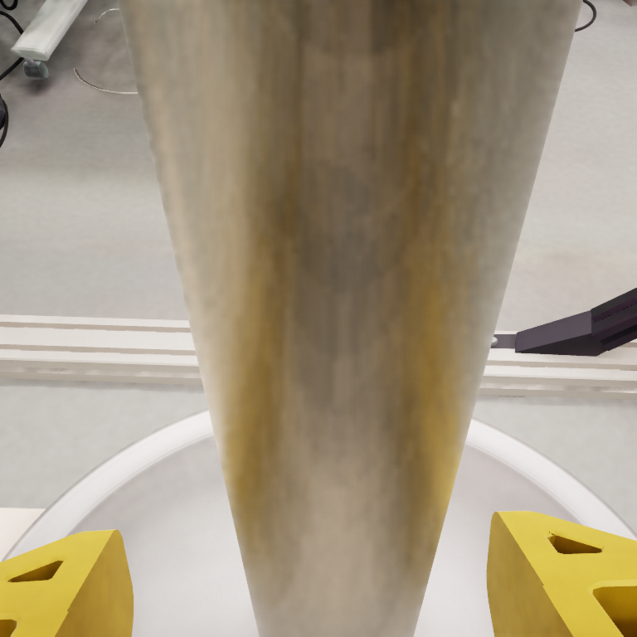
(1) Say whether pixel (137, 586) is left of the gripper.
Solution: yes
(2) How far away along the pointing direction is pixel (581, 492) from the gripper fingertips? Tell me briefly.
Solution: About 5.5 cm.
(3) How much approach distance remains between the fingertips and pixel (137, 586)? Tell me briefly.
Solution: 2.9 cm in the pointing direction.
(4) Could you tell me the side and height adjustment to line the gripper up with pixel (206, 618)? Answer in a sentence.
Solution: Move 1.8 cm to the left and 3.9 cm down.
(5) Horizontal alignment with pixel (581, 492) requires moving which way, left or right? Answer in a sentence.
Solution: It's right for pixel (581, 492).
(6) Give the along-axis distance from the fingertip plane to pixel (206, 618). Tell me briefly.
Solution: About 2.1 cm, forward only.
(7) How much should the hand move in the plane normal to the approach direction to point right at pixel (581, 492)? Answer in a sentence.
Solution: To line the gripper up with pixel (581, 492) in its own frame, it should move 6.1 cm to the right and 4.3 cm down.
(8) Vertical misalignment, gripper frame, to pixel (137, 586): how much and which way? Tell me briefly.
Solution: Approximately 4.0 cm down.
